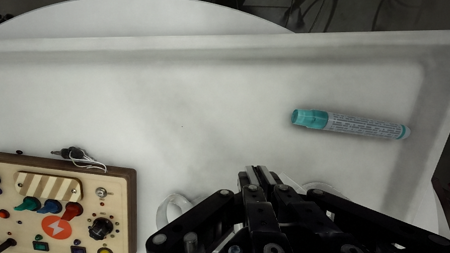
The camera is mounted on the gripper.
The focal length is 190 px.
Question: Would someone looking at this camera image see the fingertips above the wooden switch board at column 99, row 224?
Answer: Yes.

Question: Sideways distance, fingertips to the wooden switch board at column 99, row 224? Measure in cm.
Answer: About 18.2 centimeters to the left.

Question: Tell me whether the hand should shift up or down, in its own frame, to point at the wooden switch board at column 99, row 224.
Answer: Move the gripper down.

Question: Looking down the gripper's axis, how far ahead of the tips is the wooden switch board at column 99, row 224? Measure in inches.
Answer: 2.0 inches or so.

